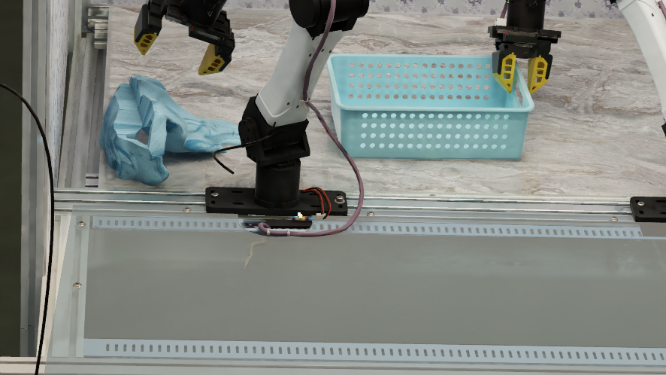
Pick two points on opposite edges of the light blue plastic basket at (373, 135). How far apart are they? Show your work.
True span: about 30.1 cm
Edges: (330, 105), (534, 107)
Span in the image = sqrt((534 - 330)^2 + (107 - 105)^2) = 204 px
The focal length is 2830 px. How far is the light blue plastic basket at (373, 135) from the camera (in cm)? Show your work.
Distance = focal length * true span / span in the image = 2830 * 30.1 / 204 = 417.6 cm
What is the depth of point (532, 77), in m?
4.282
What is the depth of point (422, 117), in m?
4.328
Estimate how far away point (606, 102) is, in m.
4.434
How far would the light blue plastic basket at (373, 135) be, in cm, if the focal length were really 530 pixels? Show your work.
Distance = focal length * true span / span in the image = 530 * 30.1 / 204 = 78.2 cm
